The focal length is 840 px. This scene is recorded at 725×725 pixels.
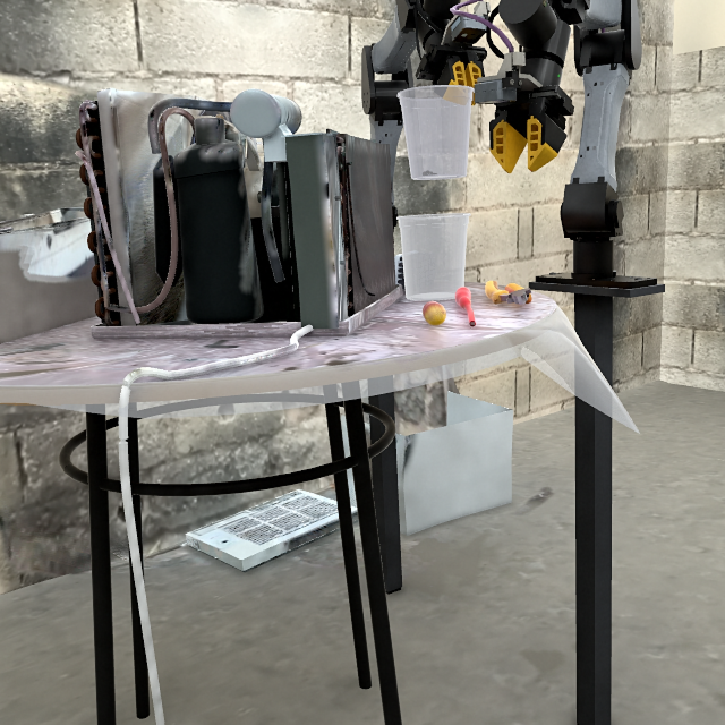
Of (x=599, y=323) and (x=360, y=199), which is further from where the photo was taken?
(x=599, y=323)

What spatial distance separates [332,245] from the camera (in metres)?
0.963

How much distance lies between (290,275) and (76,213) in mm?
515

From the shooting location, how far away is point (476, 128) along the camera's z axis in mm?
2942

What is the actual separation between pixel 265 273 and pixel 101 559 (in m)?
0.432

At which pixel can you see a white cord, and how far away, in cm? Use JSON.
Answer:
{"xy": [129, 519], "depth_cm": 77.5}

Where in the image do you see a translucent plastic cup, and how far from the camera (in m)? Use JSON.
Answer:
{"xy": [426, 133], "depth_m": 1.247}

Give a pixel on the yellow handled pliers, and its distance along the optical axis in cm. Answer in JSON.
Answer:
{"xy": [512, 293], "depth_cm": 114.9}

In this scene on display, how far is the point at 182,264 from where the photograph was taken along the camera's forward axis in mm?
1062

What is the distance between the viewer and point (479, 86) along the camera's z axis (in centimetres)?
104.5

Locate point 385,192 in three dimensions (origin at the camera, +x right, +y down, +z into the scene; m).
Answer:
(0.035, -0.257, 1.271)

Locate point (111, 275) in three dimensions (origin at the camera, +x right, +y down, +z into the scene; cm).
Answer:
(-31.9, -11.0, 107.3)

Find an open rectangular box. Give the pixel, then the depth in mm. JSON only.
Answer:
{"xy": [471, 475], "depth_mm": 2385}

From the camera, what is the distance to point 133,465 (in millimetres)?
1452

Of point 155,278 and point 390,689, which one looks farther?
point 390,689

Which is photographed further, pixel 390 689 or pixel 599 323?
pixel 599 323

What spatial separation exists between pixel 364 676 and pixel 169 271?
96.7 cm

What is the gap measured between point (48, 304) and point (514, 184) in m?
2.263

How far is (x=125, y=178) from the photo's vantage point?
1057mm

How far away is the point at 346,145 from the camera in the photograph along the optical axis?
1.035m

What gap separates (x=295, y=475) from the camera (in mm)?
1078
